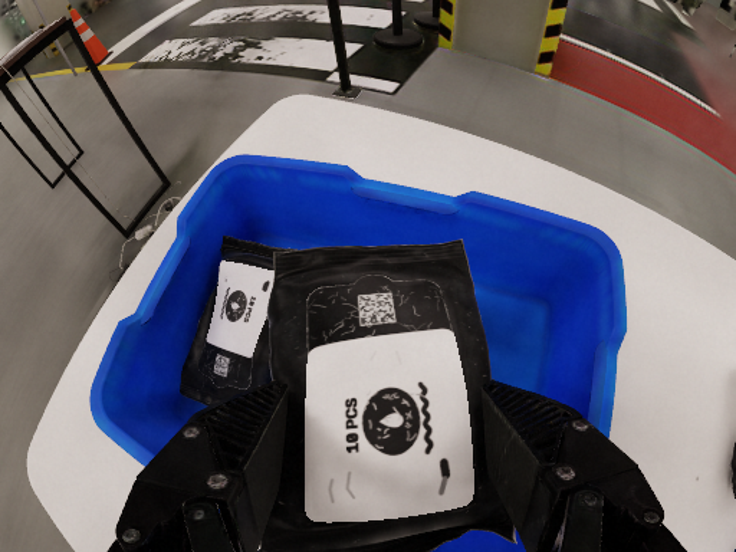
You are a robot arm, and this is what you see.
Out of pixel [700, 362] and pixel [118, 189], the one further from the camera is pixel [118, 189].
The distance from the camera to pixel [230, 249] is 27.4 centimeters.
Of pixel [577, 168] and pixel [332, 236], the shallower in depth is pixel [332, 236].
Looking at pixel [298, 108] and pixel [25, 377], the camera sits closer to pixel [298, 108].
